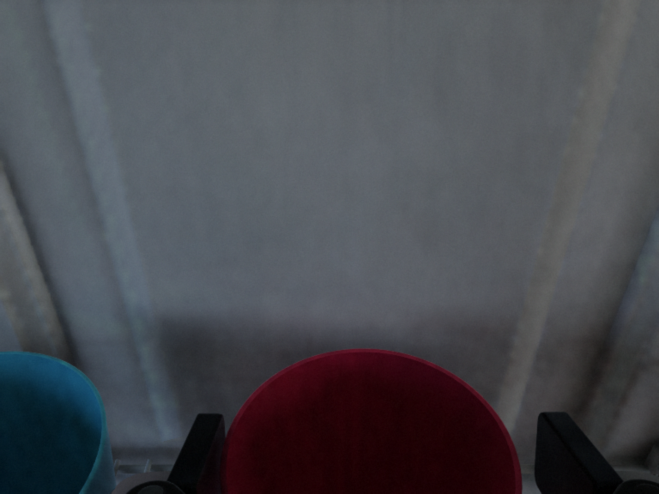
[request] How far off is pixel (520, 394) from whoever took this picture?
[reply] 24.6 centimetres.
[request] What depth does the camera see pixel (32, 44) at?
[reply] 16.0 centimetres.
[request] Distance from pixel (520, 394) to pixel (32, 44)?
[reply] 20.7 centimetres.
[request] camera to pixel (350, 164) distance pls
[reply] 17.6 centimetres.
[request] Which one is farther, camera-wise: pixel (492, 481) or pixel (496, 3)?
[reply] Pixel (492, 481).
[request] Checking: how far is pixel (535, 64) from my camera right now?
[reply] 15.8 centimetres.
